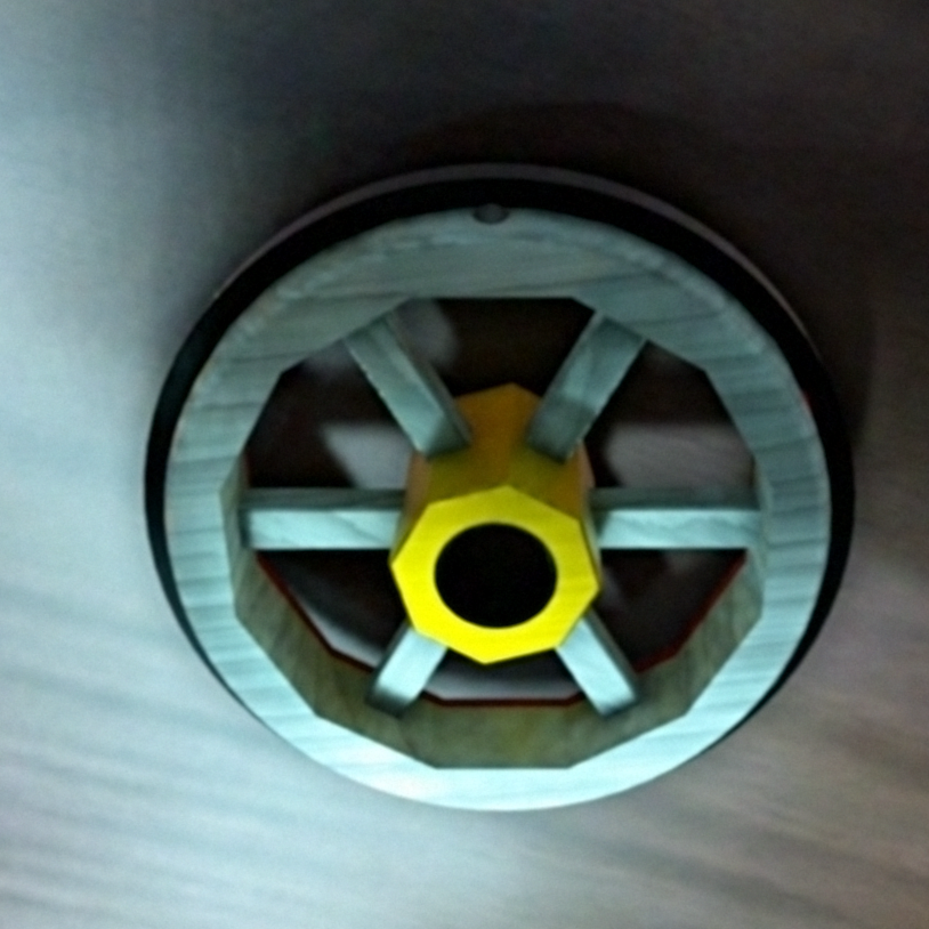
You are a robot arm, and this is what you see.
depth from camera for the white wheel About 120 millimeters.
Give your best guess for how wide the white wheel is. About 64 millimeters.
